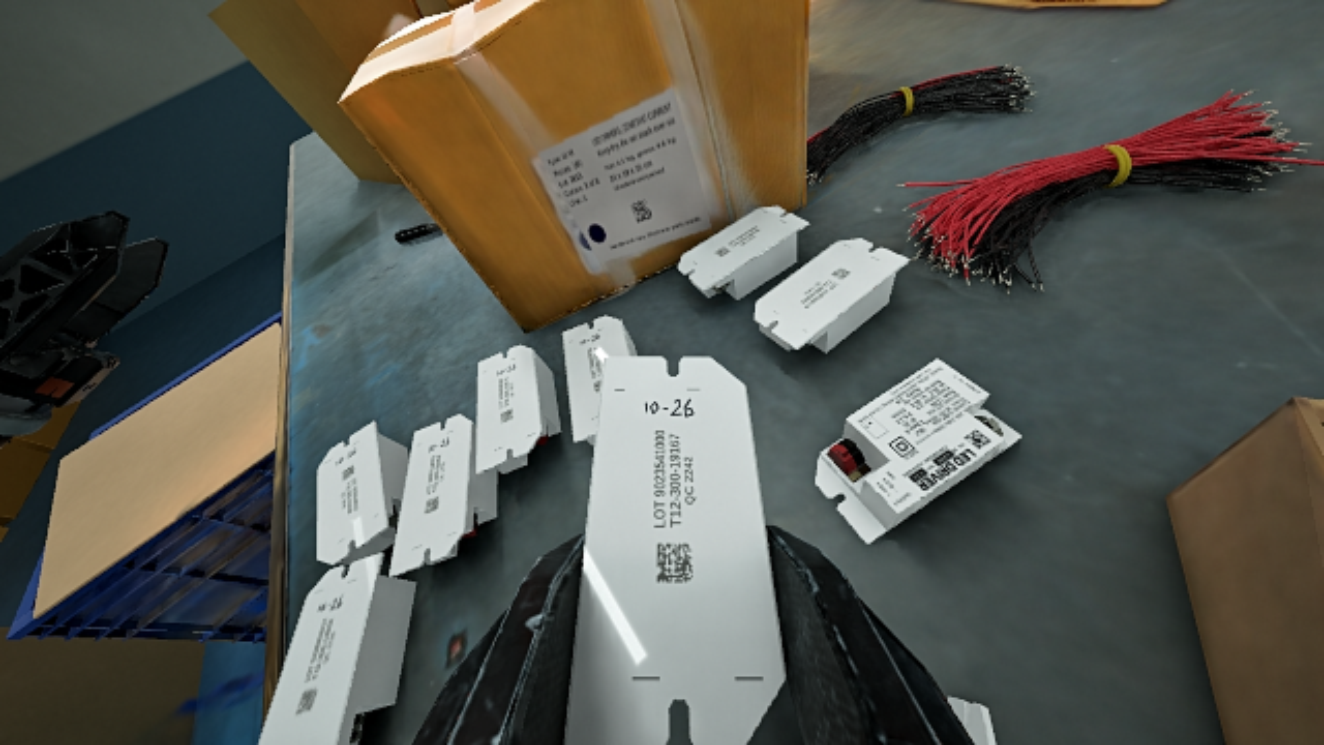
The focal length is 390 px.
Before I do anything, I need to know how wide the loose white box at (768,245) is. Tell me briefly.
A grasp on the loose white box at (768,245) requires a jaw opening of about 4.5cm.
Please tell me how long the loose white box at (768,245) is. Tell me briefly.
The length of the loose white box at (768,245) is about 8.4cm.
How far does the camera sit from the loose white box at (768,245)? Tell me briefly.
The distance between the lens and the loose white box at (768,245) is 24.5cm.
